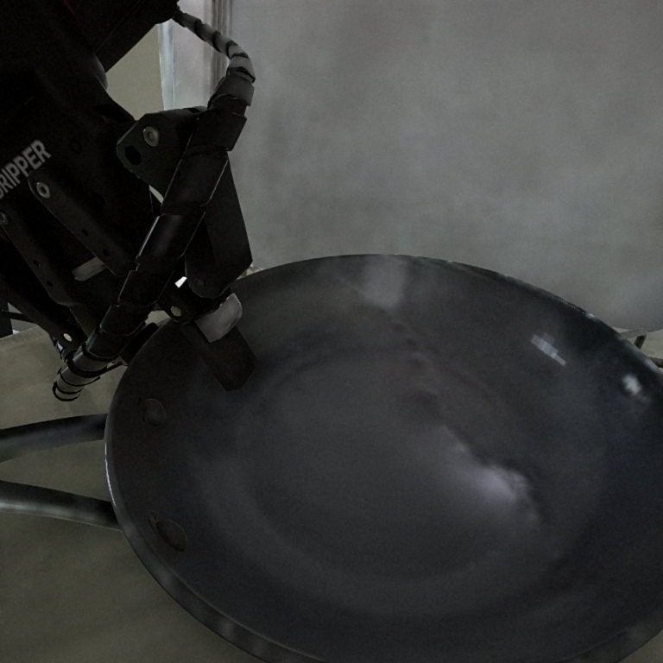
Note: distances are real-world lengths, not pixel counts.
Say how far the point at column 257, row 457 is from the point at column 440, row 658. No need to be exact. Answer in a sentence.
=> The segment joining the point at column 257, row 457 and the point at column 440, row 658 has a length of 0.10 m.
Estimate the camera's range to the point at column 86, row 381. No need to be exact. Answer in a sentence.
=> The depth of the point at column 86, row 381 is 0.14 m.
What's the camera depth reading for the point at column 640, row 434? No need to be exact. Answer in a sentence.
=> The distance from the camera to the point at column 640, row 434 is 0.14 m.
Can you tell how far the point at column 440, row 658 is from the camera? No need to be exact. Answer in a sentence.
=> In this image, the depth of the point at column 440, row 658 is roughly 0.09 m.
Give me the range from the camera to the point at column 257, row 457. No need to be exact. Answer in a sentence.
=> From the lens, the point at column 257, row 457 is about 0.16 m away.
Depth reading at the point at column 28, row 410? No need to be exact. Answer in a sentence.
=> The photo places the point at column 28, row 410 at a depth of 0.19 m.
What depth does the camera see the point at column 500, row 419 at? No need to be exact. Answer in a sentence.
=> Measured from the camera, the point at column 500, row 419 is 0.18 m away.
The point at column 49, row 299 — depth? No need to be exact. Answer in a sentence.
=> The z-distance from the camera to the point at column 49, row 299 is 0.18 m.
